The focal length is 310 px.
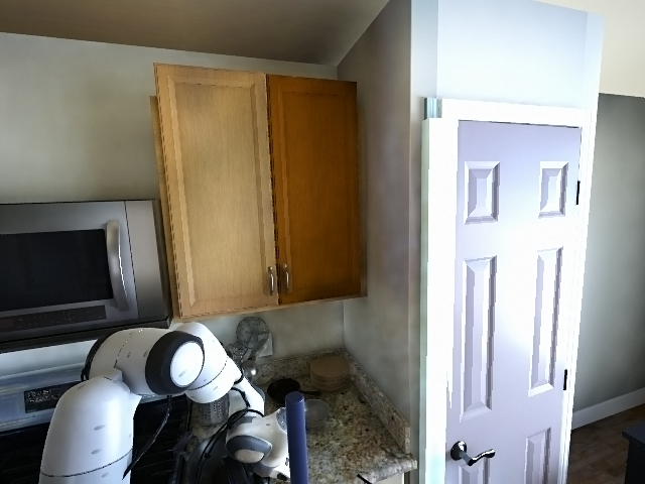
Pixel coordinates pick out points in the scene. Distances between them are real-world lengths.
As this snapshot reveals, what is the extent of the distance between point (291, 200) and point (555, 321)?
113.7 cm

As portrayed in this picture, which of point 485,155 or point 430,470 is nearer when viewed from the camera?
point 485,155

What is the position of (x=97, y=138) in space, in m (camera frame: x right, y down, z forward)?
(-0.893, -0.409, 1.216)

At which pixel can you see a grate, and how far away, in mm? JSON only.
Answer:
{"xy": [37, 465], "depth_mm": 1056}

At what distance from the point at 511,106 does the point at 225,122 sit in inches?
37.99

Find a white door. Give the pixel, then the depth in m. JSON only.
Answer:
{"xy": [499, 364], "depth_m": 1.116}

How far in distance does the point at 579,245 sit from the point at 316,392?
4.109ft

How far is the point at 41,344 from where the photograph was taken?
36.31 inches

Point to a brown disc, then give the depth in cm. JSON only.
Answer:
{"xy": [339, 365], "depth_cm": 151.3}

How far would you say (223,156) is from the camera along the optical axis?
1.07m

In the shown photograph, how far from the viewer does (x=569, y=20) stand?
3.545ft

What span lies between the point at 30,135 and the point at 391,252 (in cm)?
141.2

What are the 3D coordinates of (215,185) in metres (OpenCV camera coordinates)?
(-0.374, -0.199, 1.070)

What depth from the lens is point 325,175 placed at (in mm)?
1193

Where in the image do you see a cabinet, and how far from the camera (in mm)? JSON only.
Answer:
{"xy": [234, 259], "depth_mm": 1120}

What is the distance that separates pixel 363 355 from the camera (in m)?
1.42

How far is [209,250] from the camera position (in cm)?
109.0

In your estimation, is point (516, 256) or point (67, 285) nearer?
point (67, 285)

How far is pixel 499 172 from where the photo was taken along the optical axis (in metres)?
1.01

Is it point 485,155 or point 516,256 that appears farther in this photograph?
point 516,256

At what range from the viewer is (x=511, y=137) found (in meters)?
1.02
